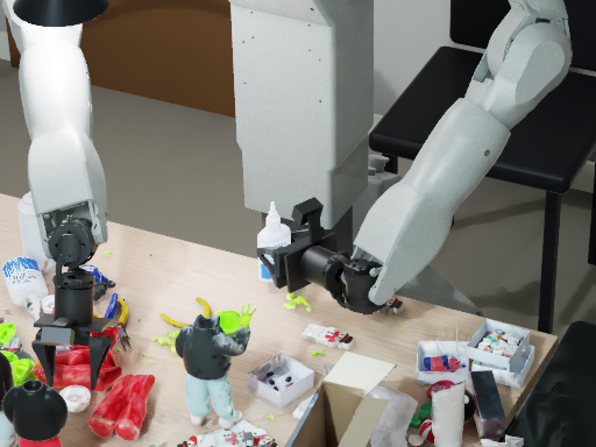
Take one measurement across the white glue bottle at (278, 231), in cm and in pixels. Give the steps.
Physical size ≈ 4.7 cm
Edge pixels: (260, 231), (289, 231)
Size in pixels = 289 − 260 = 29 px
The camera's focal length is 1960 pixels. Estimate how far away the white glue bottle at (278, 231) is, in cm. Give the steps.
Distance = focal length × physical size ÷ size in pixels = 1960 × 4.7 ÷ 29 = 317.7 cm
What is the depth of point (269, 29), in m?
3.104
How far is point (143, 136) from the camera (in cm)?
495.0
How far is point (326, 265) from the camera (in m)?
2.996
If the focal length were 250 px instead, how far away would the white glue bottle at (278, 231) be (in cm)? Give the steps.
Distance = focal length × physical size ÷ size in pixels = 250 × 4.7 ÷ 29 = 40.5 cm
